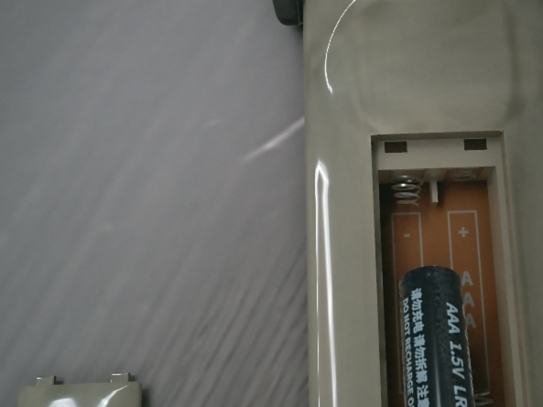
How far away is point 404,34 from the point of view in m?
0.136

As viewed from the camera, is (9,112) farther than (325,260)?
Yes

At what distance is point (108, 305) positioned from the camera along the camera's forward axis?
0.500 feet

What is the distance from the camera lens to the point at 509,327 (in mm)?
122

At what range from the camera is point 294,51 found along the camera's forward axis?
16.0cm

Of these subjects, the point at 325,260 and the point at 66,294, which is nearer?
the point at 325,260

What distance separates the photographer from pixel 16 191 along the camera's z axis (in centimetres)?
16.1

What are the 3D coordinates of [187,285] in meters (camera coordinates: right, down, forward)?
(-0.017, 0.017, 0.151)

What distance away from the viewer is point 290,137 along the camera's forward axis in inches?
6.12

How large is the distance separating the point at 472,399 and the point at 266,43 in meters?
0.092

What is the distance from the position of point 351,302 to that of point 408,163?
2.8 centimetres

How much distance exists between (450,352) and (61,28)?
0.380 feet

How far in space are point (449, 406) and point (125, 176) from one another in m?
0.088

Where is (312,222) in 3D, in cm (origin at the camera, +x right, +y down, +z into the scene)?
(0.8, 0.4, 13.4)

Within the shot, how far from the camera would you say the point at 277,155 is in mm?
155

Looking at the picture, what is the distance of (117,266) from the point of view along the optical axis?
0.154 metres

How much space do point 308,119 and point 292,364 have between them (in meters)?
0.049

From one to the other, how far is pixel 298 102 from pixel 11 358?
0.079 m

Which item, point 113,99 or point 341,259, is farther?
point 113,99

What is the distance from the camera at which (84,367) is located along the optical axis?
0.150 meters

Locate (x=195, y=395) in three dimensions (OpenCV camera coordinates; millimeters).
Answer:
(-15, 38, 146)
